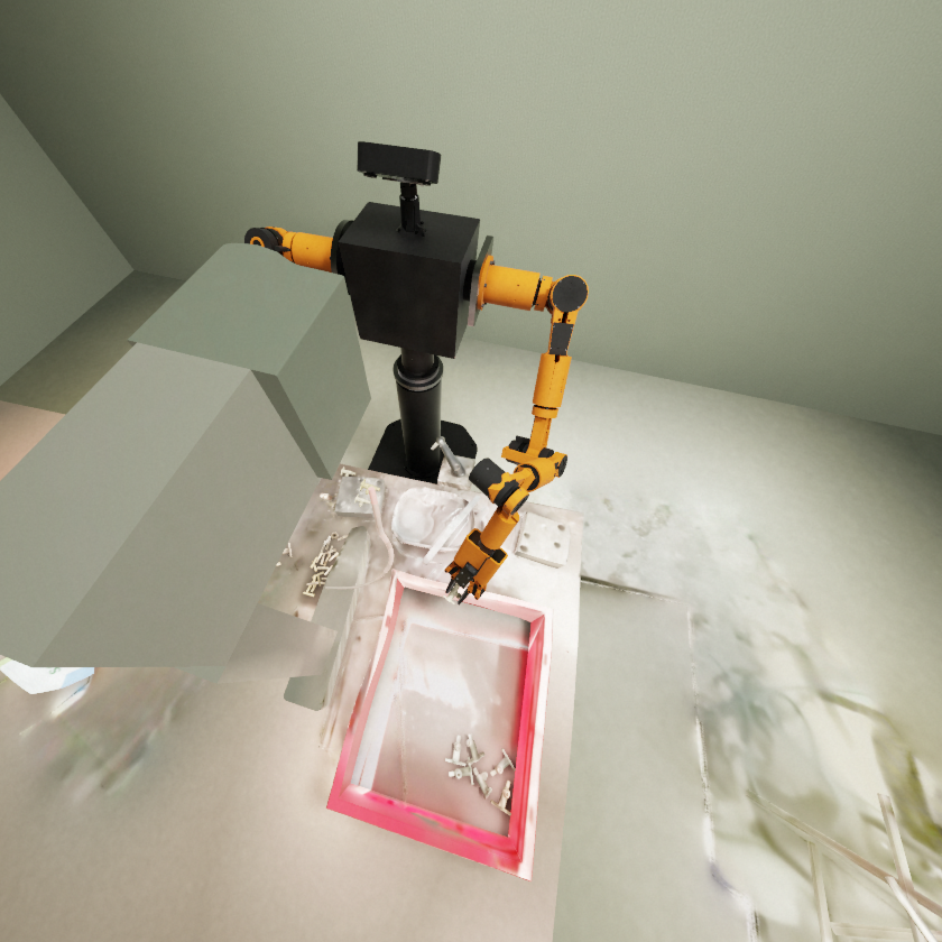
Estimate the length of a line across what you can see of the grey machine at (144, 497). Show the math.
True size ~ 44.0 cm
Opposite edges: (102, 667), (202, 265)
Size in pixels = sqrt((202 - 102)**2 + (667 - 265)**2) = 414 px
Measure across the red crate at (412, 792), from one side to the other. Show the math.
True size ~ 40.6 cm
Opposite edges: (357, 696), (542, 745)
Size in pixels = sqrt((542 - 357)**2 + (745 - 696)**2) = 191 px
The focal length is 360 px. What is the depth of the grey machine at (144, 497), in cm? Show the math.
Depth = focal length * true size / size in pixels = 360 * 44.0 / 414 = 38.3 cm
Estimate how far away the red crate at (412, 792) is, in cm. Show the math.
Depth = focal length * true size / size in pixels = 360 * 40.6 / 191 = 76.5 cm
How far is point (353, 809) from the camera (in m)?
0.704
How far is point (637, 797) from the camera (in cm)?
142.4
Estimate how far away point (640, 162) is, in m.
1.590
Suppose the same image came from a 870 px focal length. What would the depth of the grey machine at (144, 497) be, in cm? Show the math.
Depth = focal length * true size / size in pixels = 870 * 44.0 / 414 = 92.5 cm
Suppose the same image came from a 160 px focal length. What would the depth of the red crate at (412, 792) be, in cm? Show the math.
Depth = focal length * true size / size in pixels = 160 * 40.6 / 191 = 34.0 cm
